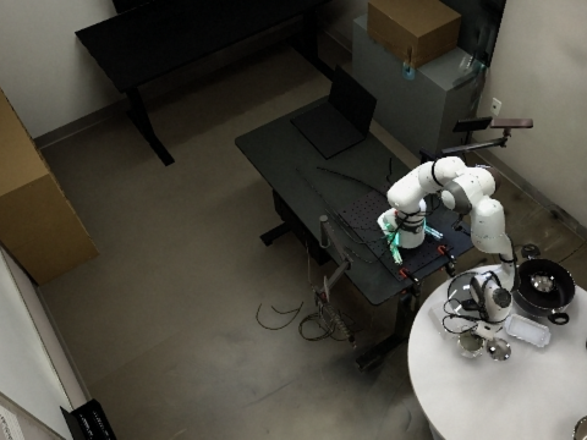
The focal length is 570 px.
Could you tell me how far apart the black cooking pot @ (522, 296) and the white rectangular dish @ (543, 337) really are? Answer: about 0.20 m
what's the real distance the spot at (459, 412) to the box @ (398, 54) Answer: about 2.17 m
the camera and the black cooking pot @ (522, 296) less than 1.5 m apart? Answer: no
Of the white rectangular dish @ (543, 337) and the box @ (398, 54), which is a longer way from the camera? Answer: the box
